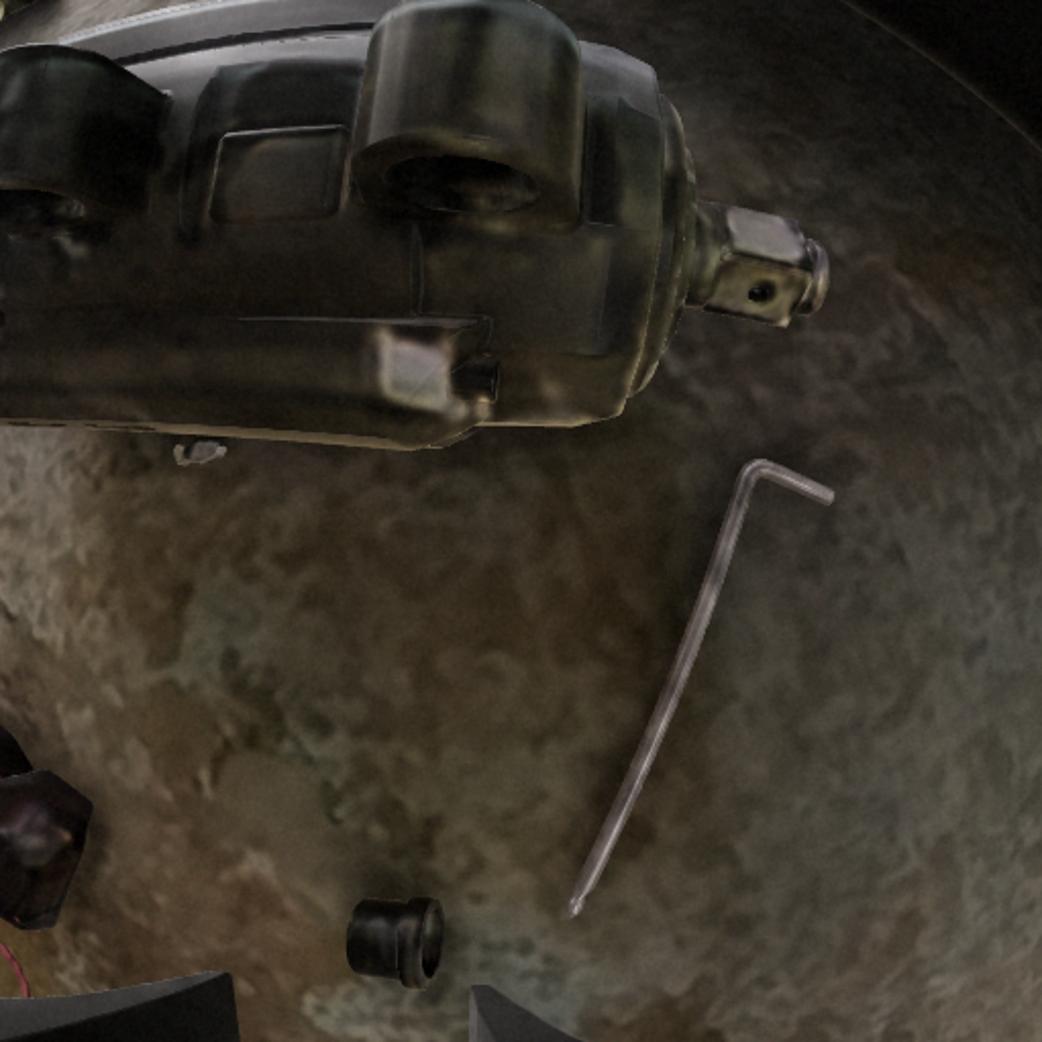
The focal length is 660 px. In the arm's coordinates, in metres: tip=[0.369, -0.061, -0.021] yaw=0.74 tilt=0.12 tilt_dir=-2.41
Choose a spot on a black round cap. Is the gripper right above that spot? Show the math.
Black round cap: pixel (372, 939)
Spot straight below the gripper: (373, 970)
Offset right in the image ≈ 0.000 m
Offset up in the image ≈ 0.006 m
Image right, in the arm's axes = (cos(yaw), sin(yaw)) = (cos(0.74), sin(0.74)) = (0.738, 0.674)
Image up, in the arm's axes = (-sin(yaw), cos(yaw)) = (-0.674, 0.738)
Move = offset right × image right + offset up × image up = 0.000 × (0.738, 0.674) + 0.006 × (-0.674, 0.738) = (-0.004, 0.004) m
Target = tip + move = (0.369, -0.061) + (-0.004, 0.004) = (0.365, -0.057) m
Length of the move = √((-0.004)² + 0.004²) = 0.006 m
Lined up (within 0.02 m)? 0.006 < 0.02, so yes
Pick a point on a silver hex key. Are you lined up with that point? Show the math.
Silver hex key: pixel (622, 812)
Spot straight below the gripper: (373, 970)
Offset right in the image ≈ 0.040 m
Offset up in the image ≈ 0.026 m
Image right, in the arm's axes = (cos(yaw), sin(yaw)) = (cos(0.74), sin(0.74)) = (0.738, 0.674)
Image up, in the arm's axes = (-sin(yaw), cos(yaw)) = (-0.674, 0.738)
Move = offset right × image right + offset up × image up = 0.040 × (0.738, 0.674) + 0.026 × (-0.674, 0.738) = (0.012, 0.046) m
Target = tip + move = (0.369, -0.061) + (0.012, 0.046) = (0.381, -0.015) m
Length of the move = √(0.012² + 0.046²) = 0.048 m
Lined up (within 0.02 m)? 0.048 ≥ 0.02, so no
